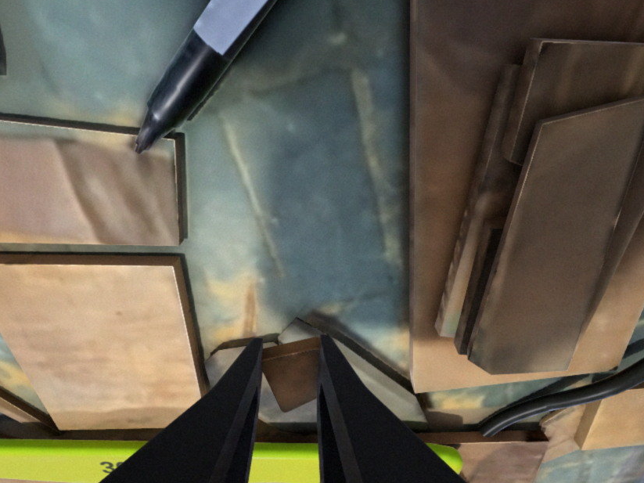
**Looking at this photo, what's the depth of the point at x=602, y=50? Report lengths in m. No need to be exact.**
approximately 0.09 metres

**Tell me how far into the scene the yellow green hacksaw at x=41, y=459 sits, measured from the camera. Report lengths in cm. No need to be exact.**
approximately 16 centimetres

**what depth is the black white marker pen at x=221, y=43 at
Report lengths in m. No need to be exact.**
approximately 0.10 metres

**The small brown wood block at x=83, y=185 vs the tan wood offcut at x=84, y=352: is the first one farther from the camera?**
no

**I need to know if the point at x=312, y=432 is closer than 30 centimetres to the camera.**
yes

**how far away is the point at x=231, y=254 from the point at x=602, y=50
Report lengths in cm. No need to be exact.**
approximately 13 centimetres

